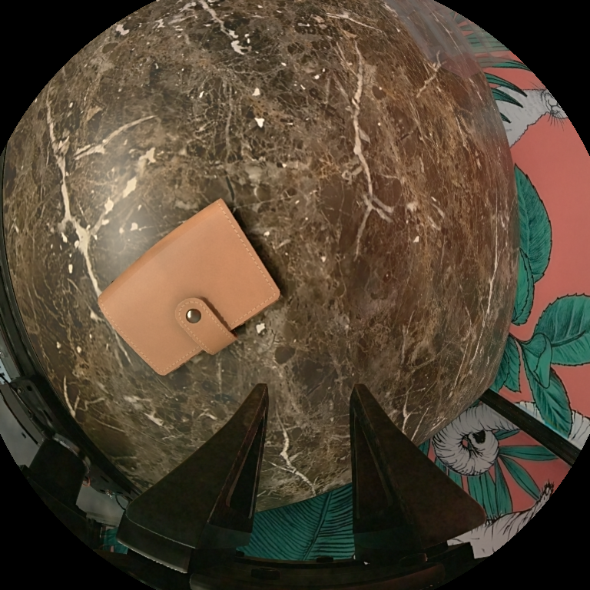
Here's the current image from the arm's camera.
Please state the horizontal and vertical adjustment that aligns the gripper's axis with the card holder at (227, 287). 4.8 cm left; 3.0 cm up
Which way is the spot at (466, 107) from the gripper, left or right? right
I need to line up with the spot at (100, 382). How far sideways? 17.4 cm left
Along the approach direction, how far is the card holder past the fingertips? approximately 5.0 cm
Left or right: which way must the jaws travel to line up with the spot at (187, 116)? left
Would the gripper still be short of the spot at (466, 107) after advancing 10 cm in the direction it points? yes
